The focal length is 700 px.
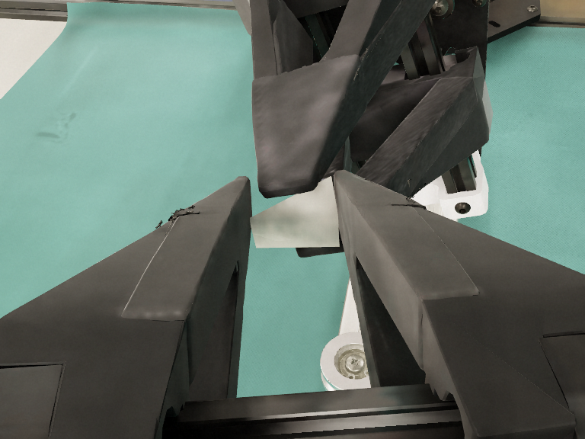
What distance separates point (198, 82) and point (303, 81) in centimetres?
45.6

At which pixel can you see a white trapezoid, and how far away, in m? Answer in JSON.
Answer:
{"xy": [290, 219], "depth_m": 0.158}

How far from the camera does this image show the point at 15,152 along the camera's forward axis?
55.4 cm

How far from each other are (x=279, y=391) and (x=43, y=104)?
34.6 cm

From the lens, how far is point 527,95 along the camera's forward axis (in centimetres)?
56.2

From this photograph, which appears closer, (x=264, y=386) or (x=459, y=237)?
(x=459, y=237)

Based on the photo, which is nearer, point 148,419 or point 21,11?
point 148,419

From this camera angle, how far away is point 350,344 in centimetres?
32.8

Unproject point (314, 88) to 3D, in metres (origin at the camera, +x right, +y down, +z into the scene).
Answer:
(0.005, -0.030, 0.161)

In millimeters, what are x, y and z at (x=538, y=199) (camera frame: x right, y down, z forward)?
(168, -14, 482)

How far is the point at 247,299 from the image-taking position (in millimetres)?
439

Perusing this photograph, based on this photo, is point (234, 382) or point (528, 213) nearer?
point (234, 382)

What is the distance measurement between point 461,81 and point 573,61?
0.431 m

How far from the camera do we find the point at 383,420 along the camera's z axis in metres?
0.086

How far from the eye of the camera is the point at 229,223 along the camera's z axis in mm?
127

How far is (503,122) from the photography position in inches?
21.30

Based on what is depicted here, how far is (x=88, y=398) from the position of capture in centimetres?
7.6

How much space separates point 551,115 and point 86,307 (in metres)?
0.514
